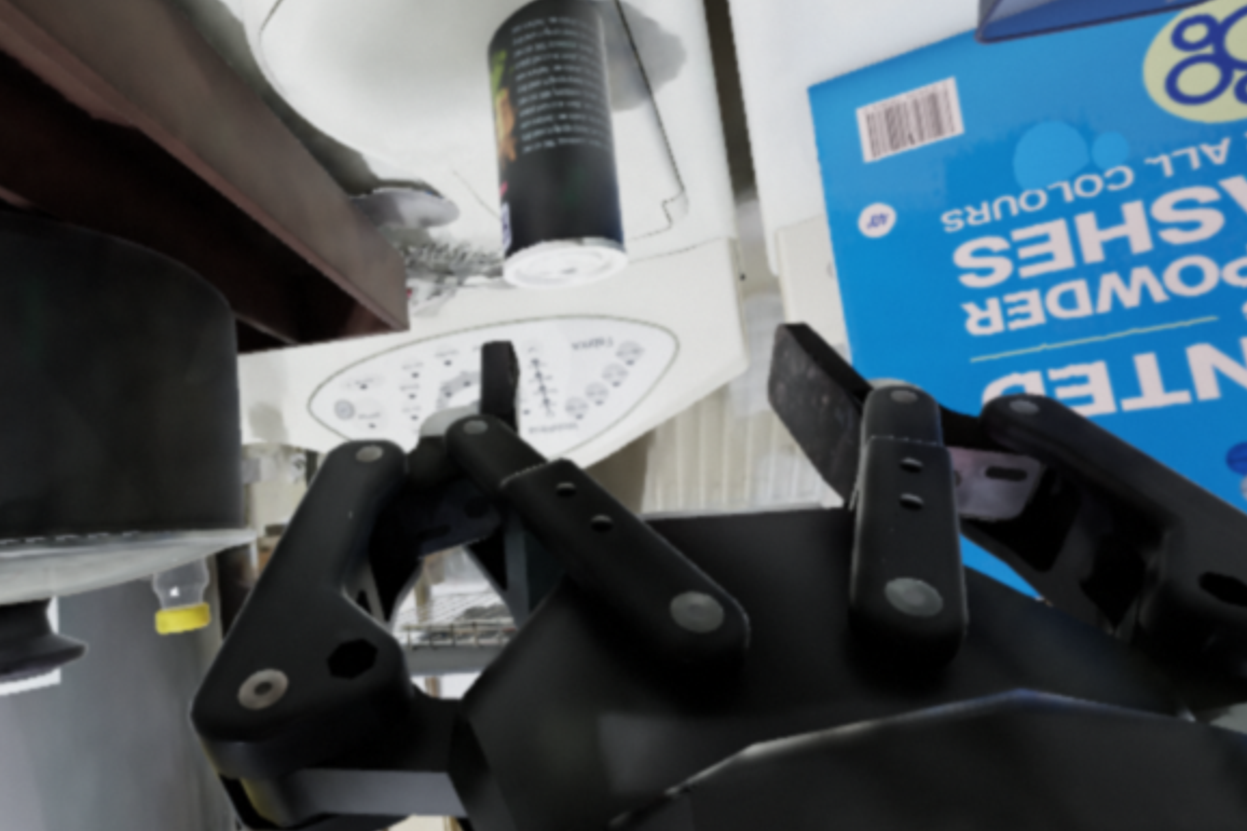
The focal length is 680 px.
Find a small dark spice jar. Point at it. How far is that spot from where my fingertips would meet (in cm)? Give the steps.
Where the fingertips would meet: at (639, 357), depth ≈ 17.3 cm
Small dark spice jar: at (574, 171), depth ≈ 22.0 cm
Forward = object depth - fingertip depth = 22.0 - 17.3 = 4.7 cm
Right of the fingertips ≈ -1.4 cm
Down from the fingertips ≈ -6.6 cm
Distance = sqrt(forward^2 + right^2 + down^2) = sqrt(4.7^2 + (-1.4)^2 + (-6.6)^2) = 8.2 cm
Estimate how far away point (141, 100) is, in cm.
19.5
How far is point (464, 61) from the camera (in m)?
0.243
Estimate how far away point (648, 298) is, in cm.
54.6
